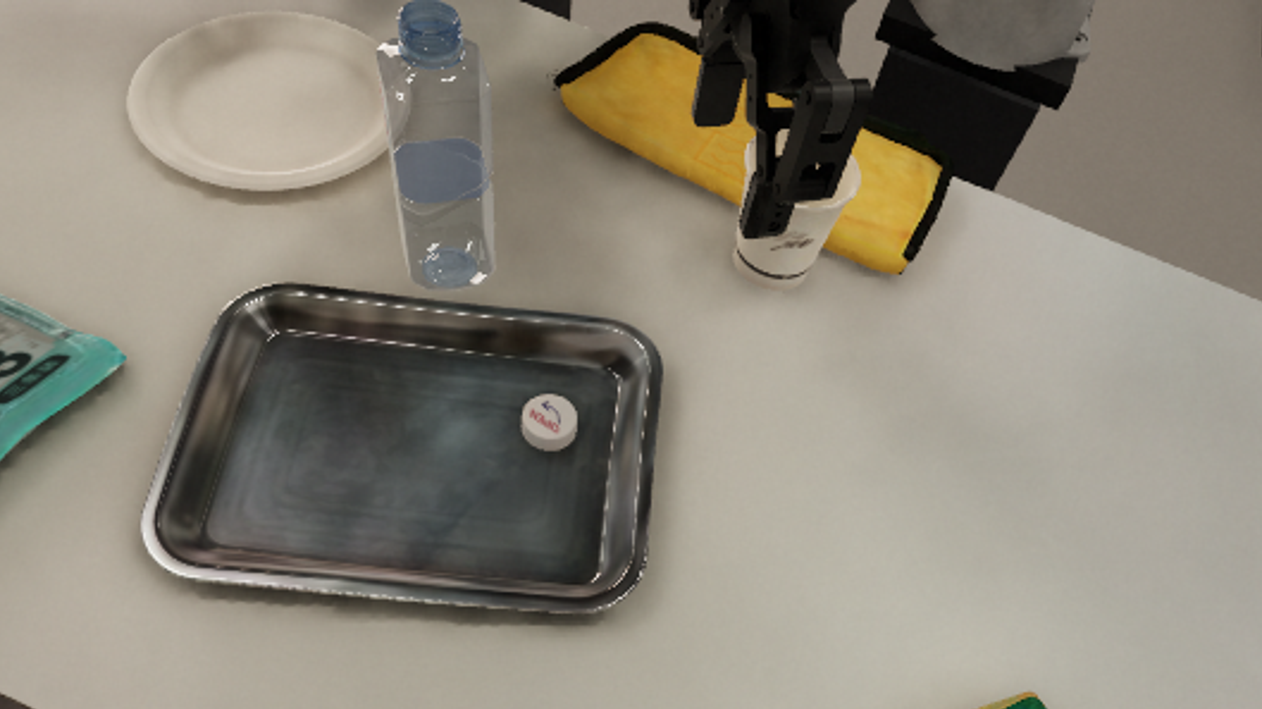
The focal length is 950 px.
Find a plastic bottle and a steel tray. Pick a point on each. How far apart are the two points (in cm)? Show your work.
Plastic bottle: at (428, 72), depth ≈ 47.0 cm
Steel tray: at (380, 504), depth ≈ 51.4 cm
Gap in the image plane ≈ 22.2 cm
Depth gap = 51.4 − 47.0 = 4.4 cm
Distance = √(gap in the image plane² + depth gap²) = √(22.2² + 4.4²) = 22.6 cm
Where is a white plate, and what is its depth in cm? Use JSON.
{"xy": [301, 108], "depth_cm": 66.2}
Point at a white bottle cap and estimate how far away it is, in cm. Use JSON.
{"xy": [547, 426], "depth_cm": 54.3}
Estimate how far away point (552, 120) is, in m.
0.70
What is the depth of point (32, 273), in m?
0.56
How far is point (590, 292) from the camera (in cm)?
61.9
